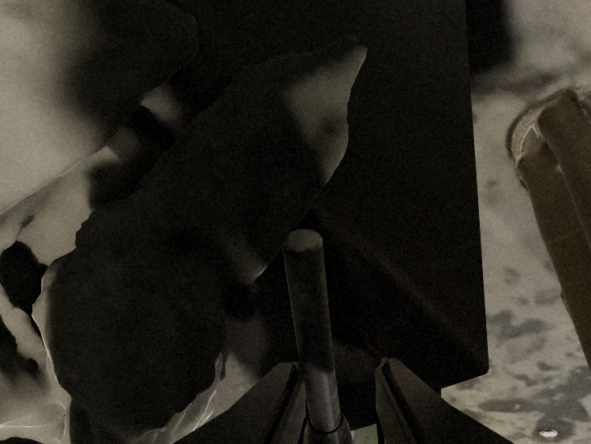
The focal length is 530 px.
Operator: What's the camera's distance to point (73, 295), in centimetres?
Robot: 8.2 centimetres.
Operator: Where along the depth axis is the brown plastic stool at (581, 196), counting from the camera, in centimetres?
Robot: 32.6 centimetres.
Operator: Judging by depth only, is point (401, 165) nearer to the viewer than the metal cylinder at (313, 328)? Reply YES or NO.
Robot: NO.
